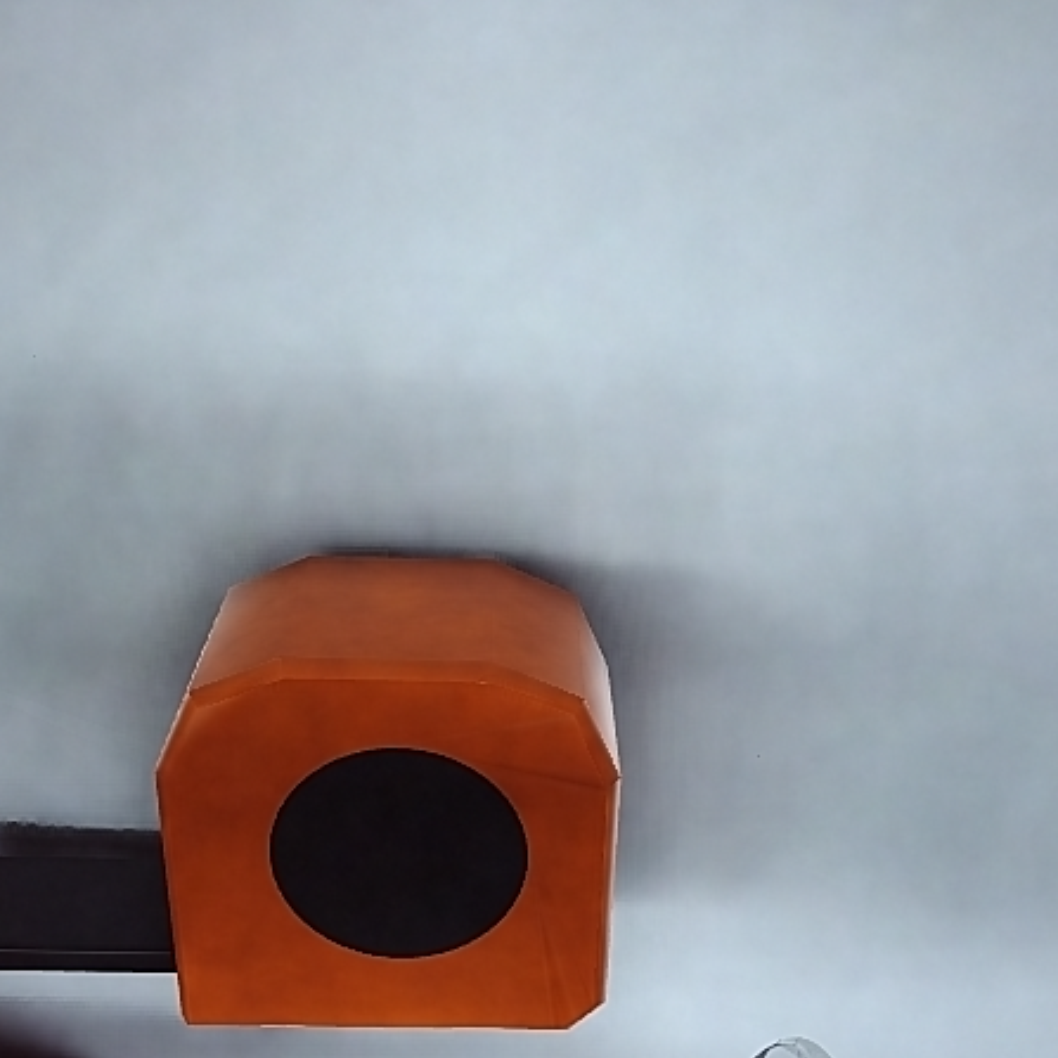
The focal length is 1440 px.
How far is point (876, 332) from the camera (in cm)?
14.8
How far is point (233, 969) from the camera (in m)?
0.152
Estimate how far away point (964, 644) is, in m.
0.165
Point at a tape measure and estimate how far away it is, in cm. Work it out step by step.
Position in the image: (306, 862)
Opposite edges: (256, 1024), (261, 575)
Size in the image = √((261 − 256)² + (1024 − 575)²) = 449 px
Real size ≈ 4.8 cm
Distance = focal length × real size ÷ size in the image = 1440 × 4.8 ÷ 449 = 15.4 cm
